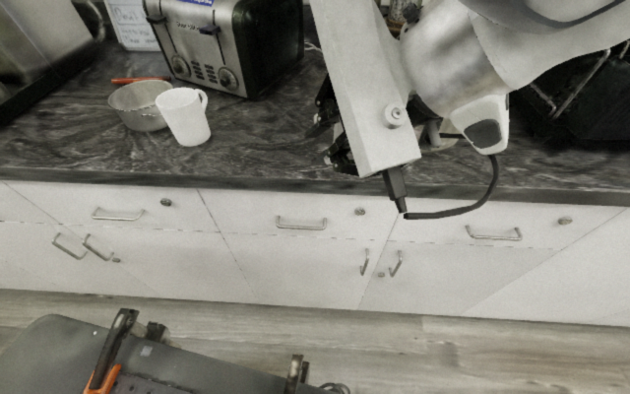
Which sits closer to the camera, the cupboard door seen at (429, 292) or the cabinet door seen at (201, 252), in this frame?
the cabinet door
Which sits closer to the camera, the surface at (38, 376) or the surface at (146, 78), in this frame?
the surface at (38, 376)
Which sits closer to the camera, the surface at (152, 285) or the surface at (571, 248), in this frame?
the surface at (571, 248)
Which sits closer to the camera, the surface at (353, 38) or the surface at (129, 298), in this frame?
the surface at (353, 38)
Compute the depth of the surface at (411, 87) in camera coordinates.
0.185 meters
